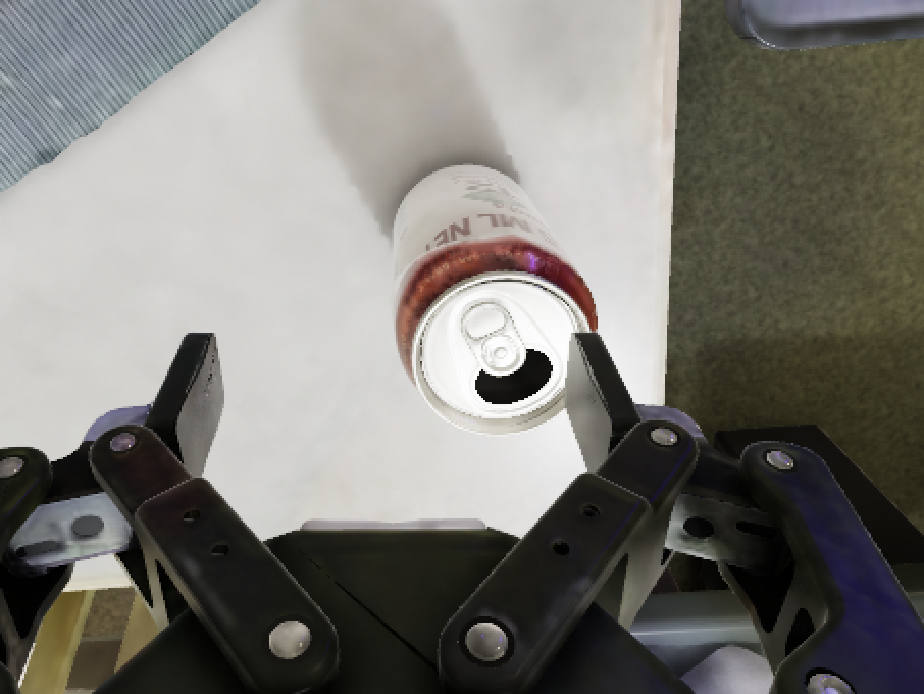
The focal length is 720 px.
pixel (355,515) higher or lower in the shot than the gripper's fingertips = lower
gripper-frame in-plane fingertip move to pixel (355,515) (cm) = 2.3 to the left, 19.1 down
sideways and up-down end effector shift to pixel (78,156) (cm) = 14.0 to the left, 0.2 up
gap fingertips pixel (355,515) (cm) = 22.9
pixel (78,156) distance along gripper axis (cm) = 14.3
